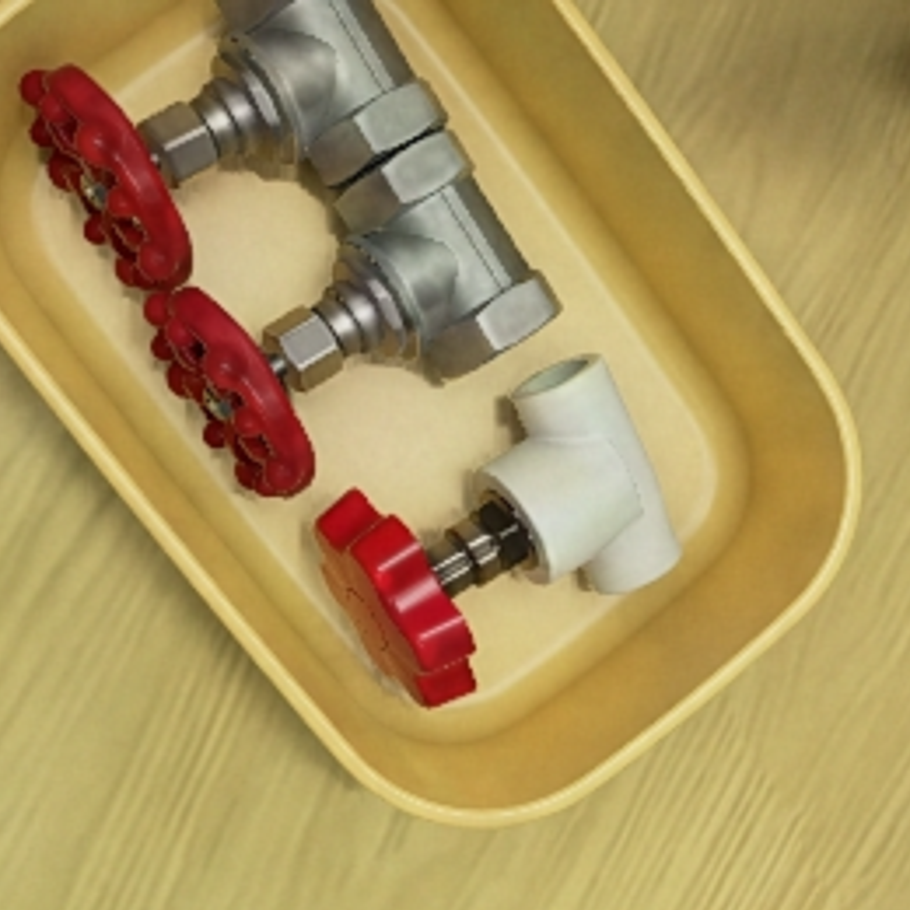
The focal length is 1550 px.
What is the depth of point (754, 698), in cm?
48.1
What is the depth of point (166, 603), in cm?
44.3
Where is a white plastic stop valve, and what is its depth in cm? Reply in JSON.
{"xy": [547, 533], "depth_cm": 41.9}
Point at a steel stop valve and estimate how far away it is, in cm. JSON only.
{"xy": [337, 78], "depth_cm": 40.9}
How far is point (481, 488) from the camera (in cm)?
43.7
